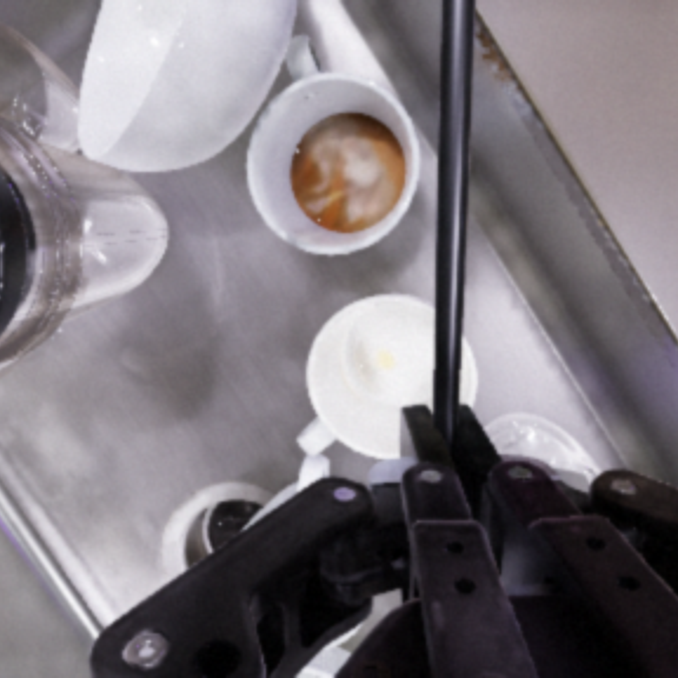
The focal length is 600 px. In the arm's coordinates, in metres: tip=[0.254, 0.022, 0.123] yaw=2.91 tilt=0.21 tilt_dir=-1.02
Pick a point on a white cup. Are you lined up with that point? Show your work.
White cup: pixel (342, 161)
Spot straight below the gripper: (419, 333)
Offset right in the image: about -0.046 m
Offset up in the image: about 0.104 m
Image right, in the arm's axes = (cos(yaw), sin(yaw)) = (cos(2.91), sin(2.91)) = (-0.973, 0.230)
Image up, in the arm's axes = (-sin(yaw), cos(yaw)) = (-0.230, -0.973)
Move = offset right * image right + offset up * image up = -0.046 * (-0.973, 0.230) + 0.104 * (-0.230, -0.973) = (0.021, -0.112) m
New position = tip + move = (0.254, 0.022) + (0.021, -0.112) = (0.275, -0.090) m
Length of the move = sqrt(0.021^2 + (-0.112)^2) = 0.114 m
Lined up (within 0.02 m)? 0.114 >= 0.02, so no
